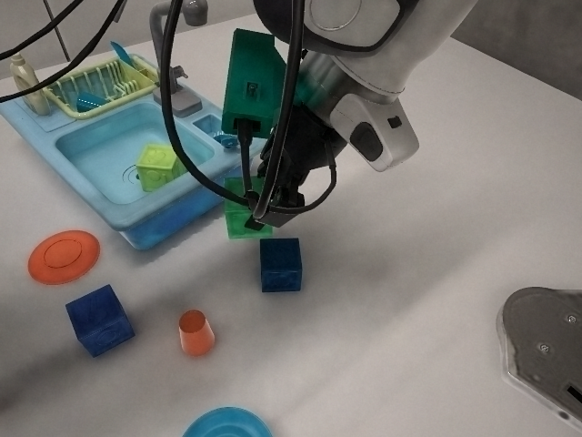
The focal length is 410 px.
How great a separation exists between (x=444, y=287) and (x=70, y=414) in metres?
0.501

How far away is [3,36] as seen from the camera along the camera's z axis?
0.856 meters

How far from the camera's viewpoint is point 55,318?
0.530 meters

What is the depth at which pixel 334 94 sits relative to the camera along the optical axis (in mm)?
333

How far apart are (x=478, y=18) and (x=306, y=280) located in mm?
890

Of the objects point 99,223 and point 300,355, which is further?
point 99,223

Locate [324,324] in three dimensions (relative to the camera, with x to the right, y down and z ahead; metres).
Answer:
(0.044, 0.141, 0.538)

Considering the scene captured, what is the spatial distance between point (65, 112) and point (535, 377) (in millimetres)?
764

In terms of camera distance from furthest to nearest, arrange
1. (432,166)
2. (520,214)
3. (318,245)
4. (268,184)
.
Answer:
(432,166)
(520,214)
(318,245)
(268,184)

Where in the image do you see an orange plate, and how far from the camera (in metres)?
(69, 264), 0.575 metres

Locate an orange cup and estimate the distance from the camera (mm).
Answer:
[192,331], 468 mm

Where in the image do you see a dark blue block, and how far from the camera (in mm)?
[277, 277], 541 mm

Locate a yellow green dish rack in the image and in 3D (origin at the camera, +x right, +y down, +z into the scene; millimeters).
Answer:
(144, 82), at (-270, -250, 745)

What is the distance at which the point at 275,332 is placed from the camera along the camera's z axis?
52.8 centimetres

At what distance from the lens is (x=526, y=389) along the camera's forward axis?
47.8 cm

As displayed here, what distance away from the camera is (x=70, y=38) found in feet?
3.067

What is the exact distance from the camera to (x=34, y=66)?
3.034 feet

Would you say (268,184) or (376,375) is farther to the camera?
(376,375)

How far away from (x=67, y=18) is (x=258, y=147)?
623 millimetres

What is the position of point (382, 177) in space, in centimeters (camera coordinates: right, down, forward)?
(16.5, -7.3, 73.3)

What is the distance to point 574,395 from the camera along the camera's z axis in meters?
0.469
